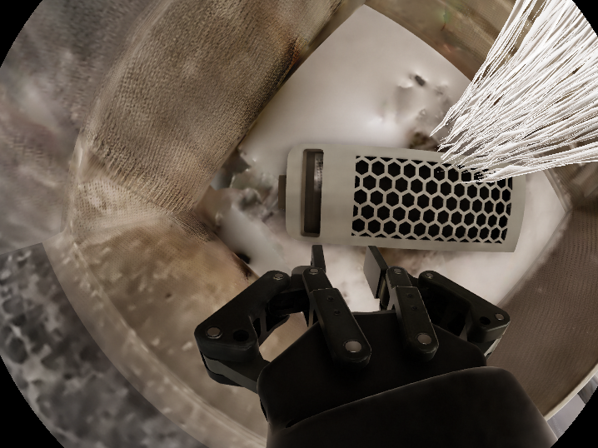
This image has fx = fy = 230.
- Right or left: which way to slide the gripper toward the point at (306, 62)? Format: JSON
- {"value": "left"}
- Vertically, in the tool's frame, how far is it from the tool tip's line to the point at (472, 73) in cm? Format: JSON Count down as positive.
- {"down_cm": -17.2}
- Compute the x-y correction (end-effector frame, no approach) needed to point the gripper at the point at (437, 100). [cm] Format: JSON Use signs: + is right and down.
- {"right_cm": 10.9, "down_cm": -13.4}
